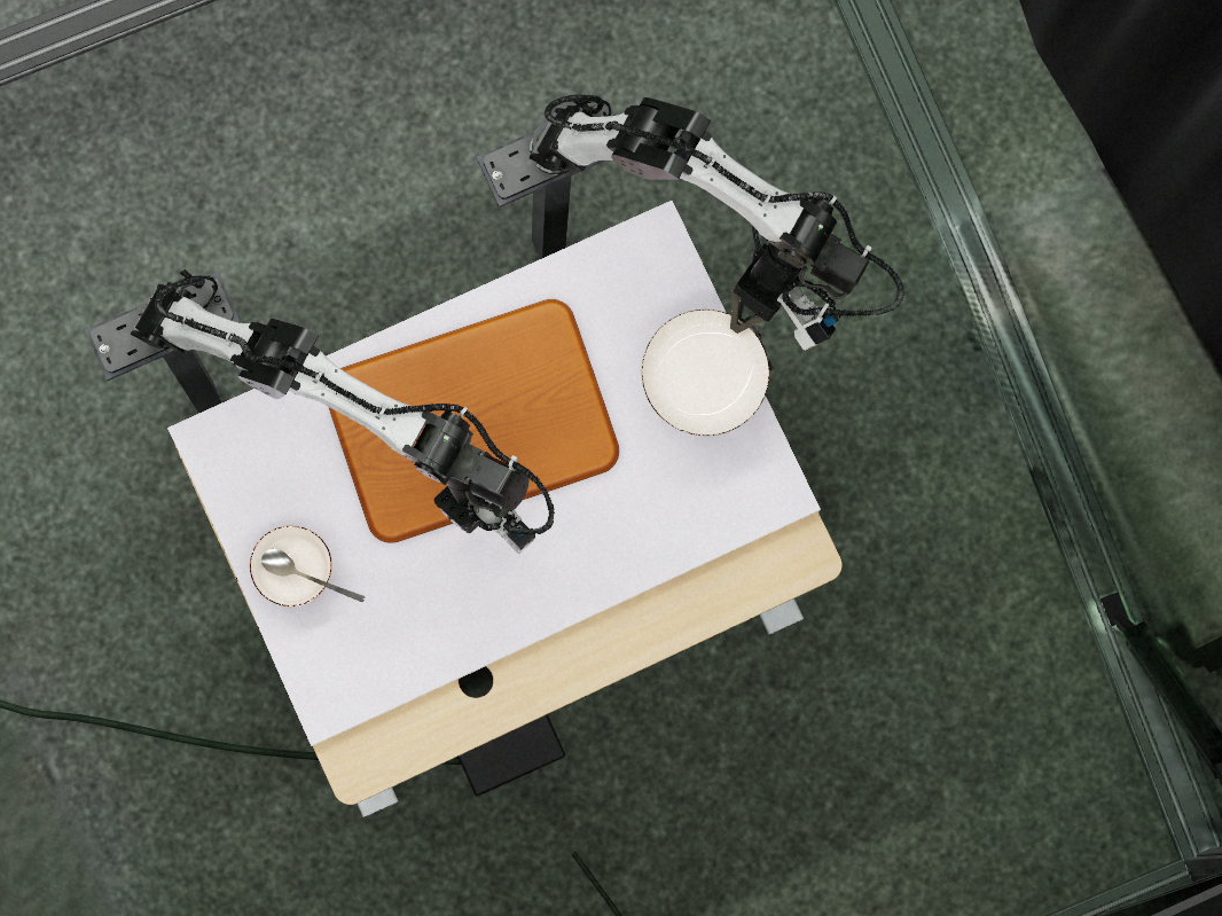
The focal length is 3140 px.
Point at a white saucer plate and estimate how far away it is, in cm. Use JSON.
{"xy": [711, 357], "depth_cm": 443.7}
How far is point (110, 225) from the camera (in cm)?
522.3
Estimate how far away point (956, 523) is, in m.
5.140
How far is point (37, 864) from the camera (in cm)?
507.7
